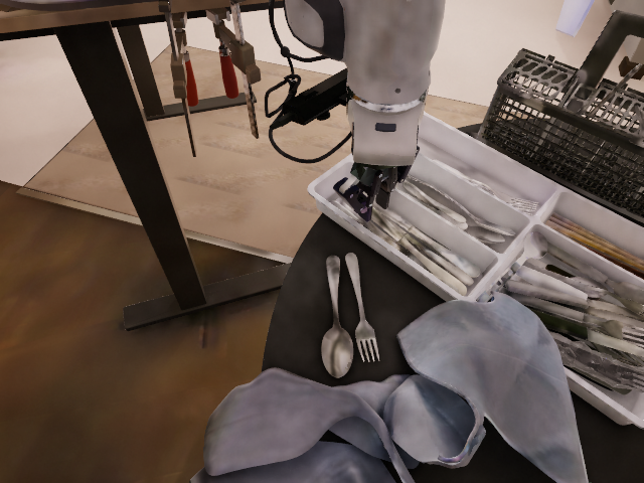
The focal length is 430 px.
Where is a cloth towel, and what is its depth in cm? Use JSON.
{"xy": [263, 424], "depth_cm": 44.1}
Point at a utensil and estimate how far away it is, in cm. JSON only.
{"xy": [639, 309], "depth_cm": 53.8}
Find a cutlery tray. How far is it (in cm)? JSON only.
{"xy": [515, 183], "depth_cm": 70.2}
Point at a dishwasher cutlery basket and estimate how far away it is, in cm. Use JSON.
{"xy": [618, 24], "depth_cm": 59.6}
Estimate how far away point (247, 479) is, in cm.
43.4
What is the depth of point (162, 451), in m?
1.112
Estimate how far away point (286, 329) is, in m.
0.543
